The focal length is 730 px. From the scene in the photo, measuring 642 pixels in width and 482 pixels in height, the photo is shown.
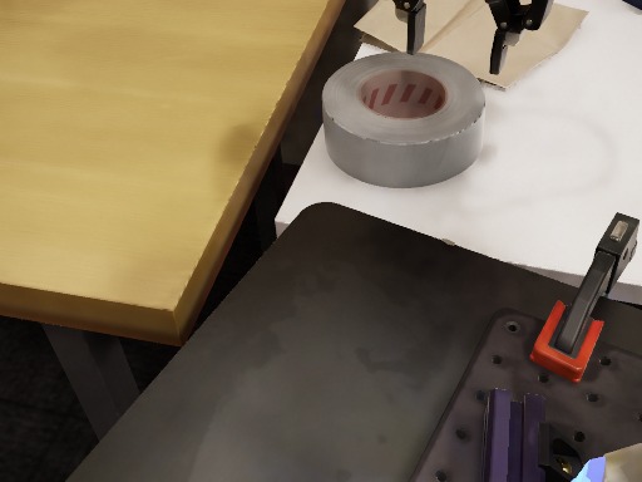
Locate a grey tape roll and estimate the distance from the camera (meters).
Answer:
(378, 96), 0.692 meters

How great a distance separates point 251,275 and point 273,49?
0.369 metres

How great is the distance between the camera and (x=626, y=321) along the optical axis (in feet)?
1.391

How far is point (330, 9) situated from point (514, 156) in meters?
0.308

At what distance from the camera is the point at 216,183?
610mm

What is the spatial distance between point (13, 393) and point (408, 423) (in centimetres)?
115.9

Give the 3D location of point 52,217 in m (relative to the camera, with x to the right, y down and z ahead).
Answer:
(-0.216, -0.019, 0.590)

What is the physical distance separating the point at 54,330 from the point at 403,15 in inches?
19.20

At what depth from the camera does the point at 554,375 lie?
38.6 centimetres

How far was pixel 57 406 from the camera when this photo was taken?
52.21 inches

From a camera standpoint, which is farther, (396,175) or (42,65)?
(42,65)

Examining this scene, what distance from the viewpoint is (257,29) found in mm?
791

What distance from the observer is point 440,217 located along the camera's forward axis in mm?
613

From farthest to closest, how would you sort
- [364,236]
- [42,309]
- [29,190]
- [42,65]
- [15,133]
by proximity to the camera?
[42,65] → [15,133] → [29,190] → [42,309] → [364,236]

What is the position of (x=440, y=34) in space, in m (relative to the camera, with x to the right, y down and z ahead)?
(0.133, -0.228, 0.812)

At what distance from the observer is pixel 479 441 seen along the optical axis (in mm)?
361

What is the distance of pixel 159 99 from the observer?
2.307 ft
